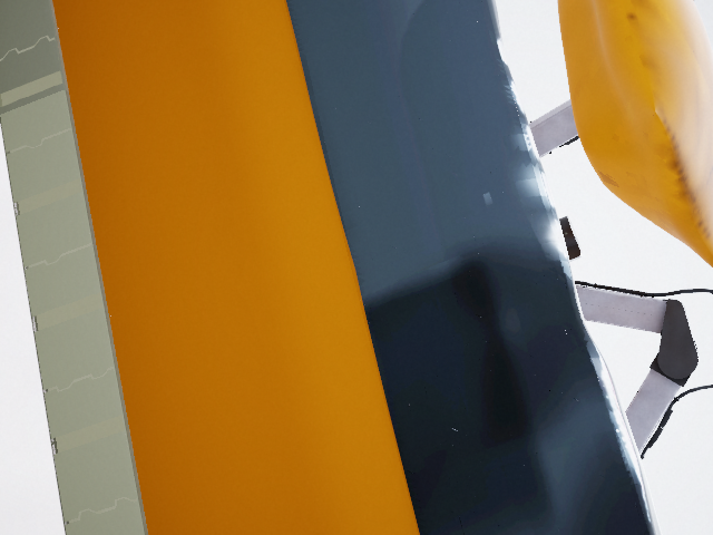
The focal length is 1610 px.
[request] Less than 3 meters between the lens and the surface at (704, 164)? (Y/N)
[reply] Y
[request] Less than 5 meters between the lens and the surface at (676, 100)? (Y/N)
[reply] Y
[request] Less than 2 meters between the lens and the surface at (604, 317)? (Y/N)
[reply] N
